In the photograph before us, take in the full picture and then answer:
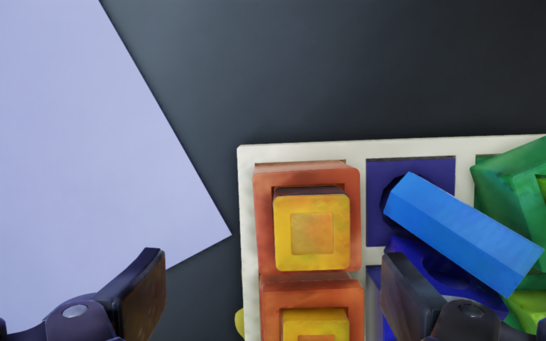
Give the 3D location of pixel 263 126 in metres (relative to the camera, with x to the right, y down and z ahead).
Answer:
(-0.006, -0.028, 0.238)

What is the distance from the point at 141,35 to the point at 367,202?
173 millimetres

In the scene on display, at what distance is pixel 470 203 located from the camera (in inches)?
9.04

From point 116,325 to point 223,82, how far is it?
0.558 ft

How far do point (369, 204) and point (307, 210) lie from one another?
0.247 feet

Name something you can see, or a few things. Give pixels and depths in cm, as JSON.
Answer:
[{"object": "blue tilted block", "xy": [491, 254], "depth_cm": 18.0}, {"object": "red block", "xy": [347, 291], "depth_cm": 19.8}]

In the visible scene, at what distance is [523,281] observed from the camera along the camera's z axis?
21.2 centimetres

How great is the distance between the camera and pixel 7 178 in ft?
0.776

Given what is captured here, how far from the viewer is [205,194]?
0.789 feet

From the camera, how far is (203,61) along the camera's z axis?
232 mm

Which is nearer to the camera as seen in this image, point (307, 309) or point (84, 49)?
point (307, 309)

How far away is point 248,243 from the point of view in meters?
0.230

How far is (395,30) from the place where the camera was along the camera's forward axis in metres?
0.232

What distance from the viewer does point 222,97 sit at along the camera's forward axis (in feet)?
0.772

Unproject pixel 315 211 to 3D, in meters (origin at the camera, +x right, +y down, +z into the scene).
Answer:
(0.019, 0.019, 0.167)

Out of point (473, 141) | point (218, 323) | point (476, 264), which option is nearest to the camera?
point (476, 264)

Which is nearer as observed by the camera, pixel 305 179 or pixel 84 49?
pixel 305 179

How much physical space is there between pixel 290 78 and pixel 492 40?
129 millimetres
